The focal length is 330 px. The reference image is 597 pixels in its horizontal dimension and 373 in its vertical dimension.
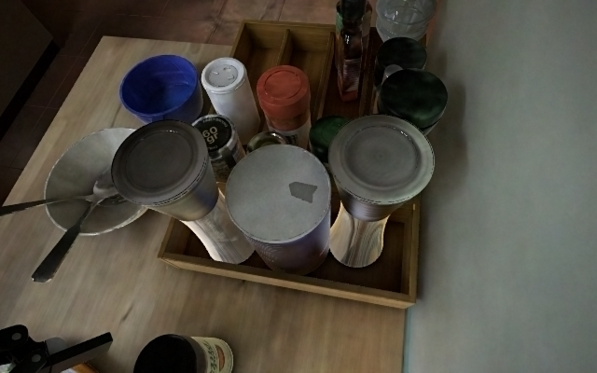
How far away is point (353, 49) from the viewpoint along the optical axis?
1.268ft

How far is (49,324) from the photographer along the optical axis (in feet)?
1.248

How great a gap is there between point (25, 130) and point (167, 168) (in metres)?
1.997

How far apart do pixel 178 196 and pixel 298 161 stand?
102mm

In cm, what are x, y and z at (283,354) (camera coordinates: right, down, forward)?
(-1.6, 17.5, 34.8)

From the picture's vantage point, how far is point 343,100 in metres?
0.464

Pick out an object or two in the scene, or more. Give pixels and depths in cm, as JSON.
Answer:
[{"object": "spoon", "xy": [72, 235], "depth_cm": 36.4}, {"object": "dark sauce bottle", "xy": [345, 76], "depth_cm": 42.3}, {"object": "pepper grinder", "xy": [348, 235], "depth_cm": 30.8}]

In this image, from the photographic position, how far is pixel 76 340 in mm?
371

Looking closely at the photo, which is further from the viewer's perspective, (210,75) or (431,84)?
(210,75)

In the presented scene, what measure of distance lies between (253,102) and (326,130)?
119mm

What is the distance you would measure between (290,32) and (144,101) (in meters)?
0.241

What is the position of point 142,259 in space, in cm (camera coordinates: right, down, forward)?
(-18.9, 8.9, 40.5)

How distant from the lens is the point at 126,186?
217 millimetres

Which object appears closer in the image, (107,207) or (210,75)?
(210,75)

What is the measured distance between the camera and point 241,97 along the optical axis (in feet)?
1.215

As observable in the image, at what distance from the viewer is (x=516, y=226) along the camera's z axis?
0.162 meters

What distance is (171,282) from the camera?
390 mm

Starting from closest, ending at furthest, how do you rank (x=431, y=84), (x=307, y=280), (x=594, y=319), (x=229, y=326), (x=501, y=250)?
(x=594, y=319) → (x=501, y=250) → (x=431, y=84) → (x=307, y=280) → (x=229, y=326)
